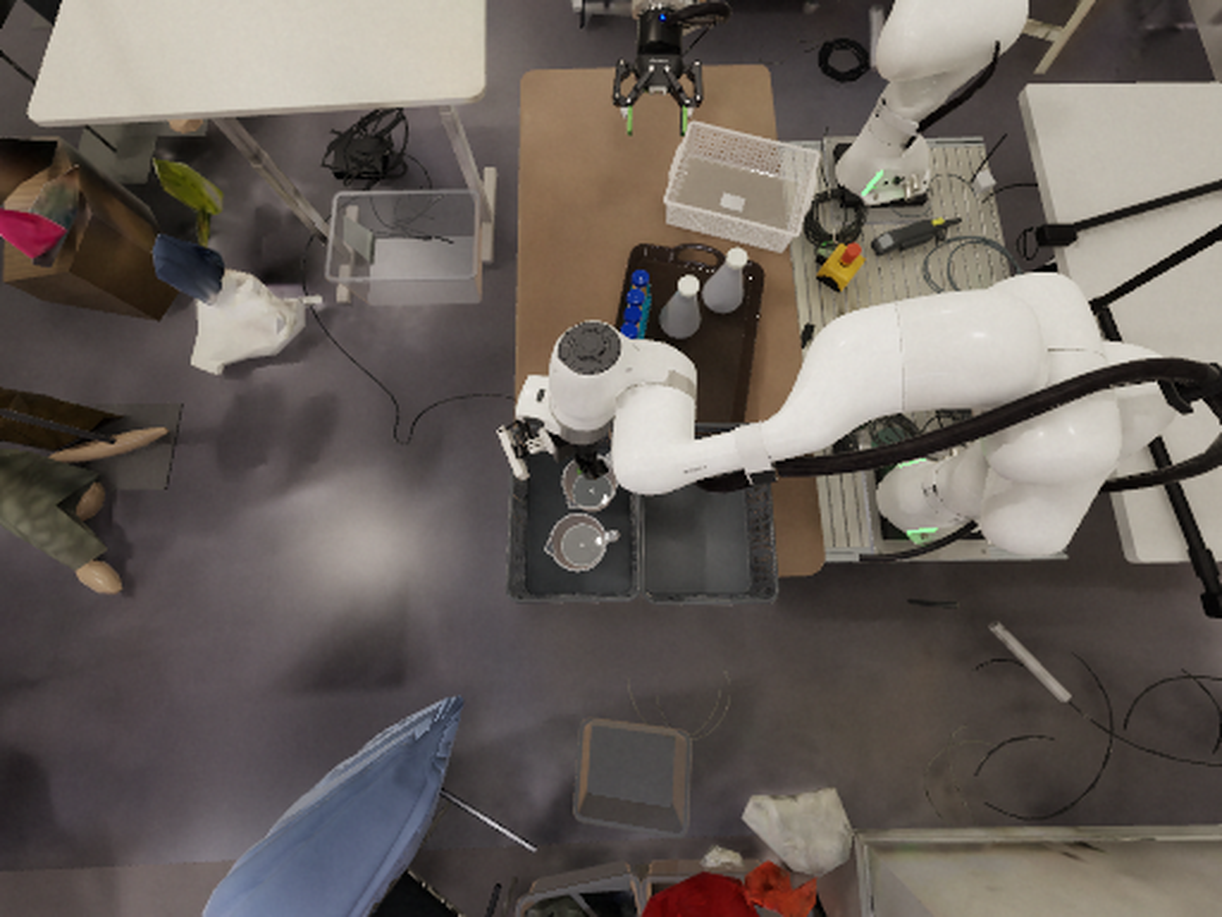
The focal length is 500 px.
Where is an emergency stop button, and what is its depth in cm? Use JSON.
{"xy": [850, 261], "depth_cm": 114.7}
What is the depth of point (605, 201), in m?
1.12
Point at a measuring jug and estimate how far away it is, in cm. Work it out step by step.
Pixel: (583, 536)
Edges: (561, 563), (596, 519)
Apparent size = sqrt((596 - 561)^2 + (563 - 519)^2) = 56 px
Real size: about 10.4 cm
Distance = focal length * real size / apparent size = 500 * 10.4 / 56 = 92.9 cm
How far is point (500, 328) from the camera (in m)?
2.03
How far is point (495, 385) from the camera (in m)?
1.97
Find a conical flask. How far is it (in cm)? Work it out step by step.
Pixel: (724, 294)
Edges: (720, 312), (724, 265)
Apparent size = sqrt((724 - 720)^2 + (312 - 265)^2) = 47 px
Real size: about 9.8 cm
Distance = focal length * real size / apparent size = 500 * 9.8 / 47 = 104.3 cm
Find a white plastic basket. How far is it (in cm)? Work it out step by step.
Pixel: (719, 201)
Edges: (670, 169), (810, 204)
Apparent size = sqrt((810 - 670)^2 + (204 - 169)^2) = 144 px
Real size: about 30.0 cm
Distance = focal length * real size / apparent size = 500 * 30.0 / 144 = 104.2 cm
